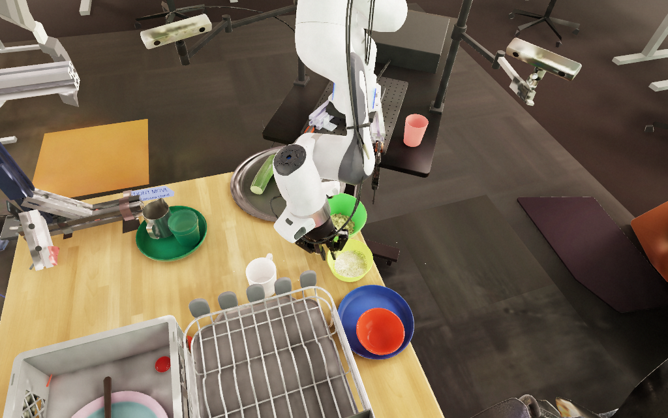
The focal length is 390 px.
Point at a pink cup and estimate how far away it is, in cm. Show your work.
Pixel: (416, 131)
Edges: (414, 146), (417, 114)
Apparent size = sqrt((417 - 414)^2 + (146 - 114)^2) = 32 px
Actual size: about 11.0 cm
Distance = focal length * actual size / apparent size = 390 * 11.0 / 32 = 134.1 cm
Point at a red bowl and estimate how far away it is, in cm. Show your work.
Pixel: (370, 328)
Edges: (356, 331), (404, 331)
Apparent size = 404 - 356 = 48 px
Actual size: about 10.9 cm
Distance = focal length * actual size / apparent size = 390 * 10.9 / 48 = 88.6 cm
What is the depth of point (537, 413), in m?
1.05
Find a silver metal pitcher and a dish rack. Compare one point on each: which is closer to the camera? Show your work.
Silver metal pitcher: at (156, 217), depth: about 110.1 cm
Dish rack: at (310, 281), depth: about 90.3 cm
Depths: 90.3 < 110.1
Answer: dish rack
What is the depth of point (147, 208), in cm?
105.4
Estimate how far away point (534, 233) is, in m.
2.13
